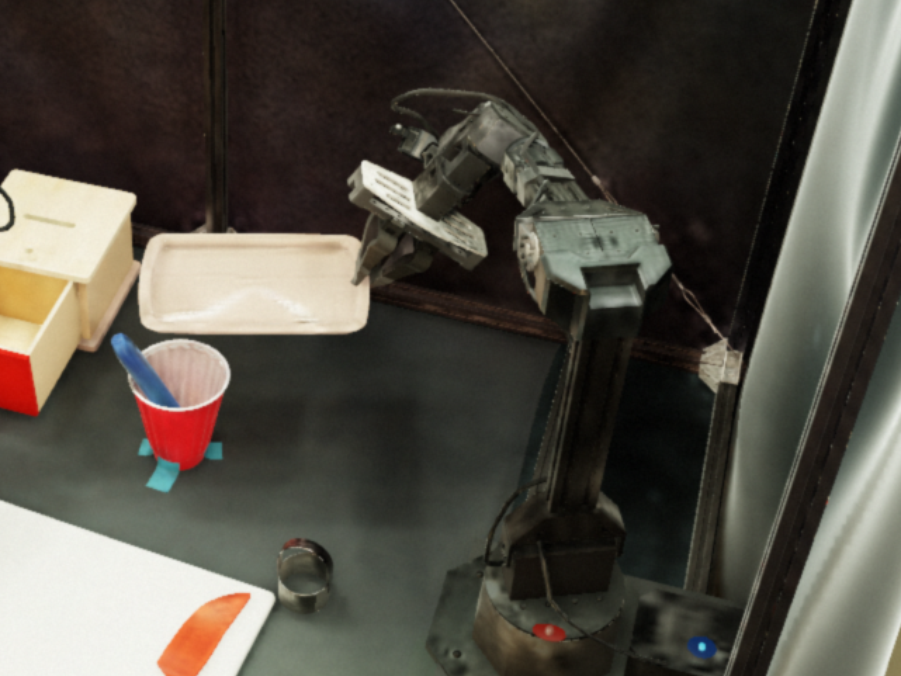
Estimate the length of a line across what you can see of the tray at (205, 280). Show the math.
Real size ≈ 22.3 cm
Edge pixels: (139, 283), (369, 283)
Apparent size = 369 - 139 = 230 px
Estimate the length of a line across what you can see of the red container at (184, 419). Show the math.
Real size ≈ 13.1 cm
Edge pixels: (174, 340), (191, 467)
Apparent size = √((191 - 174)² + (467 - 340)²) = 128 px
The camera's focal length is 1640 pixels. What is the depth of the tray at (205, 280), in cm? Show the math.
Depth = focal length × real size / apparent size = 1640 × 22.3 / 230 = 159.0 cm
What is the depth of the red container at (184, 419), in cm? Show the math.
Depth = focal length × real size / apparent size = 1640 × 13.1 / 128 = 167.8 cm
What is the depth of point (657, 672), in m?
1.41
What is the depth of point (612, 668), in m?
1.46
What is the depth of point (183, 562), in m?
1.56
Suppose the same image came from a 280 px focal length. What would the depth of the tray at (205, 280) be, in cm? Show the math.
Depth = focal length × real size / apparent size = 280 × 22.3 / 230 = 27.1 cm
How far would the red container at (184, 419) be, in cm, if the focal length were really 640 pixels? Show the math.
Depth = focal length × real size / apparent size = 640 × 13.1 / 128 = 65.5 cm
